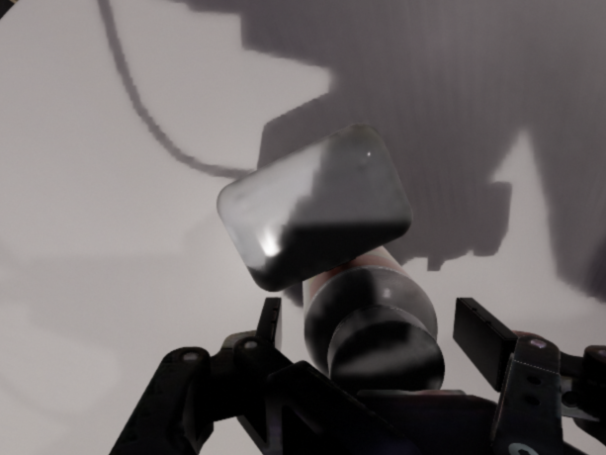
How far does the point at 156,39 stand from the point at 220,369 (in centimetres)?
17.1

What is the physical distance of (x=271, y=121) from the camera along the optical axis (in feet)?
0.623

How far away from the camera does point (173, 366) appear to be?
0.100m

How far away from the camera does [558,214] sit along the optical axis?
0.203m

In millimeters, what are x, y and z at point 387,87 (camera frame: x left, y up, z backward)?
(-47, 78, -187)

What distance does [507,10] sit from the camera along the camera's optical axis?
0.179 metres

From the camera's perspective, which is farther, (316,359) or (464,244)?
(464,244)

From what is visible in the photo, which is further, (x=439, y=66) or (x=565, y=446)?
(x=439, y=66)

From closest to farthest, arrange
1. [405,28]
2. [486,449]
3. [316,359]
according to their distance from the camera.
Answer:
[486,449]
[316,359]
[405,28]

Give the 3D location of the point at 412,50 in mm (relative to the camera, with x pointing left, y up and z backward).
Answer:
(-60, 96, -183)

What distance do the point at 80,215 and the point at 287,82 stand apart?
0.468ft

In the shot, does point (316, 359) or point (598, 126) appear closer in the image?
point (316, 359)

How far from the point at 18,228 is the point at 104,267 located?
0.175ft

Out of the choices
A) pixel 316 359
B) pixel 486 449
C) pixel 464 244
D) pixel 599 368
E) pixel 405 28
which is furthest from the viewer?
pixel 464 244

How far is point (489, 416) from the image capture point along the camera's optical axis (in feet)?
0.274

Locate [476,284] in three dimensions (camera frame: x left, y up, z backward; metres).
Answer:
(-0.109, -0.036, -0.212)

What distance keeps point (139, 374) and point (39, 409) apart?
0.073 m

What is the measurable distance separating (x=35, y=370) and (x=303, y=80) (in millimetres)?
247

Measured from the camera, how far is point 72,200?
0.198 metres

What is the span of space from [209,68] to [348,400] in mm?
175

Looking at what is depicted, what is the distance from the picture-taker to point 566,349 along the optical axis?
22.3 centimetres

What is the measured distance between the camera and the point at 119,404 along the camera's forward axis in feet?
0.744

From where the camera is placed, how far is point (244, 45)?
0.181 m
